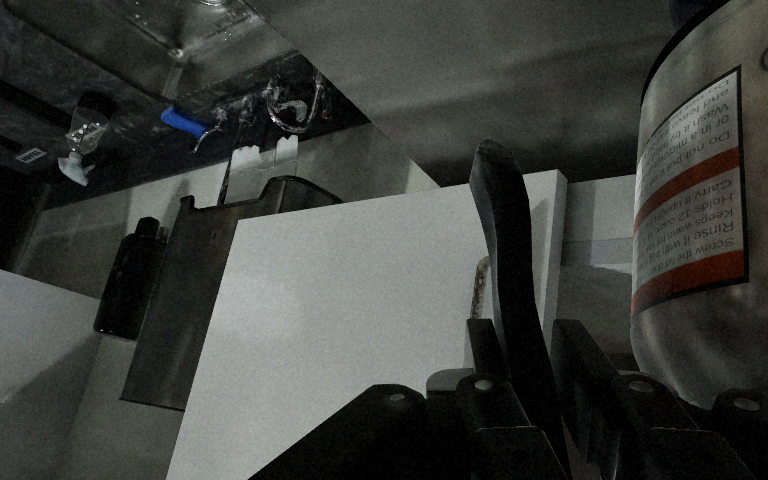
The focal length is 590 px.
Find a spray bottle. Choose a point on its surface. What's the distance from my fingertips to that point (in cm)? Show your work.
Where the fingertips would meet: pixel (518, 350), depth ≈ 16.9 cm
Spray bottle: pixel (87, 110), depth ≈ 143.1 cm
Forward = object depth - fingertip depth = 143.1 - 16.9 = 126.2 cm
Right of the fingertips ≈ -75.4 cm
Down from the fingertips ≈ -34.4 cm
Straight-line distance = √(forward² + right² + down²) = √(126.2² + (-75.4)² + (-34.4)²) = 151.0 cm
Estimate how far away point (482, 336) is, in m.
0.153
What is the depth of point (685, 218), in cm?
14.9
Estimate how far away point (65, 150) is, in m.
1.845
